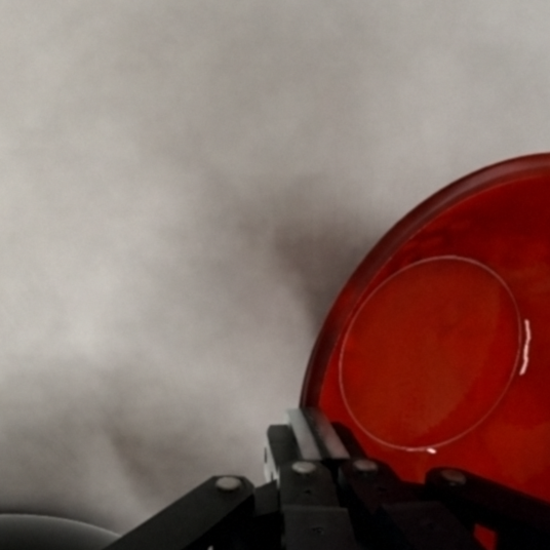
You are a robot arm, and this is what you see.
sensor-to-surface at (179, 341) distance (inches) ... 9.2
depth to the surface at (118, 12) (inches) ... 8.1
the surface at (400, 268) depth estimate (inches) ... 8.9
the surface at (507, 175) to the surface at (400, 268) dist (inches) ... 2.5
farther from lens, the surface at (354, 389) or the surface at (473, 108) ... surface at (473, 108)
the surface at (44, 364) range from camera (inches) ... 8.4
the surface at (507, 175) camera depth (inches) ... 6.7
